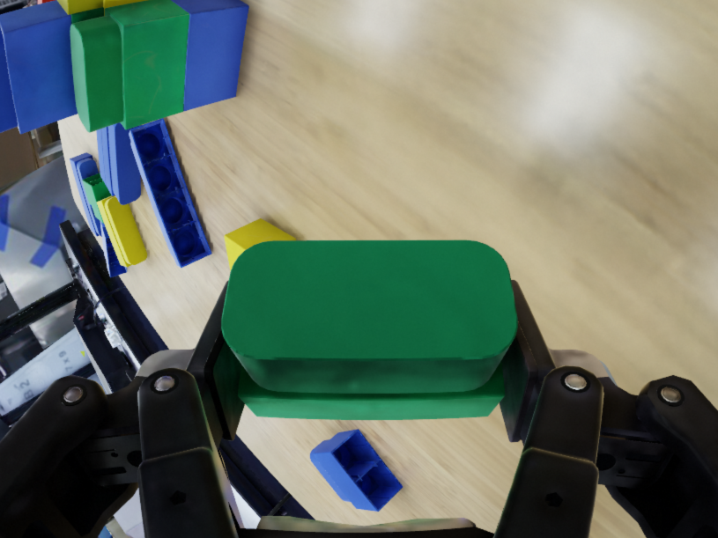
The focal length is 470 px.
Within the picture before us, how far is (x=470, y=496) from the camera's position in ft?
0.945

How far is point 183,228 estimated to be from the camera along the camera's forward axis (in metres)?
0.396

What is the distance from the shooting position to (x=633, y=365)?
16.2cm

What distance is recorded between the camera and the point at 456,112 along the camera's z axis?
17.2 cm

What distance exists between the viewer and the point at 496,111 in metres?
0.159

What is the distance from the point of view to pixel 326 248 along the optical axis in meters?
0.100

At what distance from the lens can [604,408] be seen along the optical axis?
3.03 inches

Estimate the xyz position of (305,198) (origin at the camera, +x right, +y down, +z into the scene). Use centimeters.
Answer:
(-3.1, -4.1, 26.8)

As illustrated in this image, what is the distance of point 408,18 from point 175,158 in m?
0.269

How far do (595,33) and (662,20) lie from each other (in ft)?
0.076

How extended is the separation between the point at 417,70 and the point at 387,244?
0.354 feet

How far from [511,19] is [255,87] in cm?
16.6

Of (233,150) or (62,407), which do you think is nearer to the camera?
(62,407)

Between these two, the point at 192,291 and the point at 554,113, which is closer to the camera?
the point at 554,113

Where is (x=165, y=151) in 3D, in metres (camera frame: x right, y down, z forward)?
(-0.173, -0.102, 0.379)

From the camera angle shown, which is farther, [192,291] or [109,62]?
[192,291]

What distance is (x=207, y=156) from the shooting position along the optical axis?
33.4 centimetres
